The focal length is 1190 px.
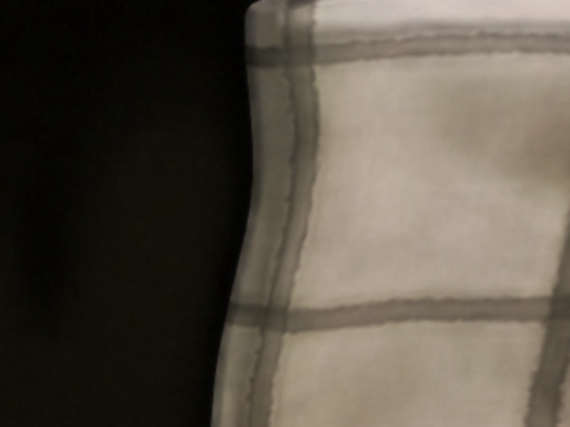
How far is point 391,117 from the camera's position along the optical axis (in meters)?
0.135

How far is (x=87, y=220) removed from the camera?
0.145 meters

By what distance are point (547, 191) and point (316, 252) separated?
2.8 cm

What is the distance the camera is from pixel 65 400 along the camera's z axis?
0.523 feet

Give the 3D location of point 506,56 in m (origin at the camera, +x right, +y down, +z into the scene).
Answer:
(0.024, -0.017, 0.133)

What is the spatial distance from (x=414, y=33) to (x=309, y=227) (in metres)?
0.027

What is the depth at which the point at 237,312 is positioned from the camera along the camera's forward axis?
14.7 cm

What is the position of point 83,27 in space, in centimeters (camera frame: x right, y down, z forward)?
(-2.3, -2.1, 13.1)

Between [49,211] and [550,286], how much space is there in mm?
62

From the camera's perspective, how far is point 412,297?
14.8cm

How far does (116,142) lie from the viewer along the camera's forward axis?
5.49 inches

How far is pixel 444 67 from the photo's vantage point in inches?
5.22

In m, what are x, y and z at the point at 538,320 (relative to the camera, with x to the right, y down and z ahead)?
(0.031, 0.013, 0.152)

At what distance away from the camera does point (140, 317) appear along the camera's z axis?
0.153 m

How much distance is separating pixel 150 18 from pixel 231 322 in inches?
1.57

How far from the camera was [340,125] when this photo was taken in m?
0.135
